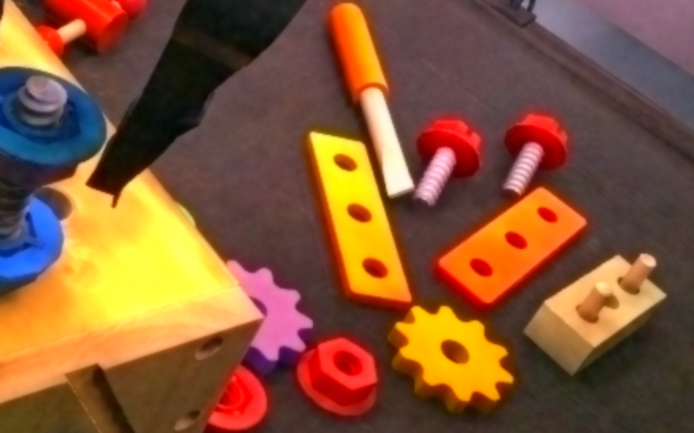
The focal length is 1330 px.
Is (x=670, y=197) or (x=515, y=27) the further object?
(x=515, y=27)

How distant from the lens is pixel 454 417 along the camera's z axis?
0.561 metres

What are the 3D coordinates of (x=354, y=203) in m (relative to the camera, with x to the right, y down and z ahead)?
(0.003, -0.006, 0.632)

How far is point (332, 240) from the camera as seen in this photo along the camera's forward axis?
24.07 inches

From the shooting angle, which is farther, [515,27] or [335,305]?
[515,27]

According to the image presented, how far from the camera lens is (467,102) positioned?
2.475 feet

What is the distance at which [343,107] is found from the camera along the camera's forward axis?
2.299 ft

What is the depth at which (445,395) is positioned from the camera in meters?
0.563

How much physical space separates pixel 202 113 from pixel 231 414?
0.739ft

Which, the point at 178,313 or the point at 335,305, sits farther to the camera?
the point at 335,305

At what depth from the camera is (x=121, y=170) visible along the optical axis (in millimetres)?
300

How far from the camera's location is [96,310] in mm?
343

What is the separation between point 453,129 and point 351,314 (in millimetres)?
131

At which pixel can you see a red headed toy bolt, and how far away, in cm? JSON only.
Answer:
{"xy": [437, 141], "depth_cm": 67.2}

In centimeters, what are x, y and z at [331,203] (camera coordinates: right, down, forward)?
(-0.8, -0.6, 62.5)

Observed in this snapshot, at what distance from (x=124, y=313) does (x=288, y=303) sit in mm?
213

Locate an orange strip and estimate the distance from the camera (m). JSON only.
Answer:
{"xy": [369, 245], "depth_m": 0.613}

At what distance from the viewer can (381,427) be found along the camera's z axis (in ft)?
1.771

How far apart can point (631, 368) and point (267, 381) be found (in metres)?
0.191
